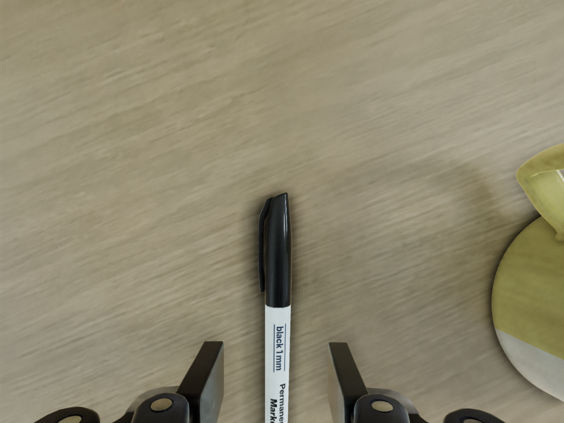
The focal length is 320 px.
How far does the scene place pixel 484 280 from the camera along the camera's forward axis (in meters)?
0.164

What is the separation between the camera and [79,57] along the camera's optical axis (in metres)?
0.162

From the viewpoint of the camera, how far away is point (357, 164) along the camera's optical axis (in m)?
0.163

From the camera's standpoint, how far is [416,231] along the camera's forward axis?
0.163 meters

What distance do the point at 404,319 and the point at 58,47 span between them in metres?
0.220

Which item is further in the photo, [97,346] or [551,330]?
[97,346]

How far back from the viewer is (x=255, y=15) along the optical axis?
16.1cm

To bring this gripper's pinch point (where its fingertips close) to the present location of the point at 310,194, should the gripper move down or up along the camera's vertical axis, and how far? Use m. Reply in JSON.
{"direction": "up", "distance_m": 0.068}

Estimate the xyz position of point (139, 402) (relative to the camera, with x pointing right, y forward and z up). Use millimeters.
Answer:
(-38, 87, -51)

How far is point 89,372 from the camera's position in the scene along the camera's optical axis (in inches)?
6.52

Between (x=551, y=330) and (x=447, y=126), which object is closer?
(x=551, y=330)

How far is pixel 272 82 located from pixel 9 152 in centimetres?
13.6

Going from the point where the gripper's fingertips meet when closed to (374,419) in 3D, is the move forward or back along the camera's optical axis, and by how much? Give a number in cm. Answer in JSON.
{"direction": "back", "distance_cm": 5.1}

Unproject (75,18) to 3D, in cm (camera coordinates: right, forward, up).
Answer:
(-10.3, 16.2, 9.6)

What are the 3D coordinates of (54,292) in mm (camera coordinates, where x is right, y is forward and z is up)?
(-115, 165, -41)

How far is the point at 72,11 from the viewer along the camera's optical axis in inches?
6.36

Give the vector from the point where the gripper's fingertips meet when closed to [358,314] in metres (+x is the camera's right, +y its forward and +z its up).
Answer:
(0.041, 0.041, 0.007)

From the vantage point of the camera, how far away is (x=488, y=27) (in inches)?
6.34

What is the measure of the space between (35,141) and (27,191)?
0.025 m

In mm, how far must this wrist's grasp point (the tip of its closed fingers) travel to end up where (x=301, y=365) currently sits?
48

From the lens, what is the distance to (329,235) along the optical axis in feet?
0.537

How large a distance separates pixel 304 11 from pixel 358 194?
0.311 feet

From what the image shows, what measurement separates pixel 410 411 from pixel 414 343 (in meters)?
0.089

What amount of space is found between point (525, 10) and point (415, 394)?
0.655ft

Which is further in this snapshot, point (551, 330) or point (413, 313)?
point (413, 313)
